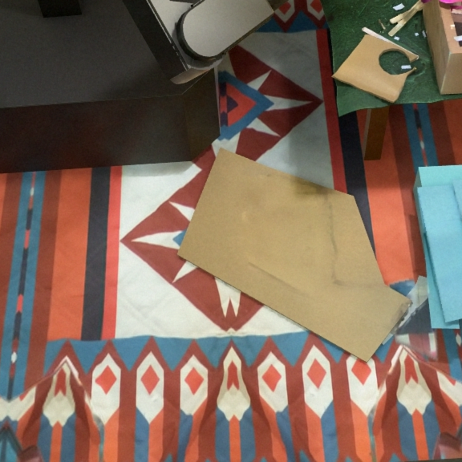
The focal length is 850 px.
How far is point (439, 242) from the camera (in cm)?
156.2
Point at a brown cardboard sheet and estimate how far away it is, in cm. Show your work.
Pixel: (283, 250)
Edges: (203, 190), (408, 307)
Apparent size = √((408 - 203)² + (307 - 190)²) = 236 px
Actual size ≈ 47.6 cm
Distance from the camera = focal length × actual size / apparent size = 850 × 47.6 / 236 = 171.4 cm
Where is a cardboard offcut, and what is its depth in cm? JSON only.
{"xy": [380, 82], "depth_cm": 151.8}
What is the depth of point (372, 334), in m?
1.574
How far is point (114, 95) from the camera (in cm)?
161.0
